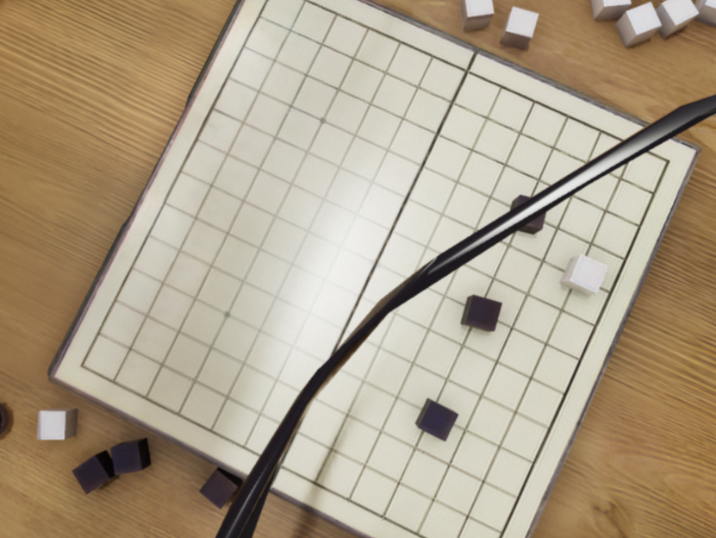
(1) If I'm looking through this camera, how far away is the black cube near x=474, y=314? In millimetres, please. Number only.
Solution: 212
(2) Tell me how far into the scene pixel x=146, y=410 sits, measured from the camera. In millimetres, please. Number only.
Solution: 217
(3) please estimate depth for pixel x=407, y=384
In millimetres, please. Number only.
Solution: 219
(4) What's the depth of pixel x=209, y=498 in this frame? In millimetres, please. Number only.
Solution: 218
(5) Estimate depth: pixel x=346, y=230. In millimetres, please. Number only.
Solution: 226
(6) distance camera pixel x=247, y=272
In millimetres, please. Number only.
Solution: 224
(7) Need depth of pixel x=320, y=484 from the camera. In millimetres, please. Number only.
Solution: 215
